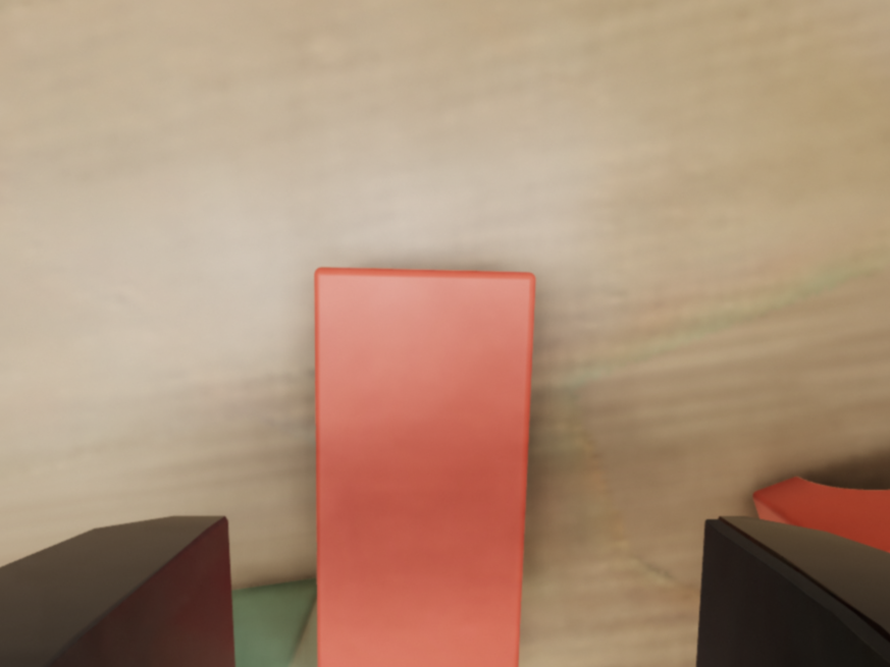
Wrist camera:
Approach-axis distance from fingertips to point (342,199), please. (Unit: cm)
5.2

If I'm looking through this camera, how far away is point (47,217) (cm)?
11.2

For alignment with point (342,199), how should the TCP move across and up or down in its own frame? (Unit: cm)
left: 2.0, then up: 5.2

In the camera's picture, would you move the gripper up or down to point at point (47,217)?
up

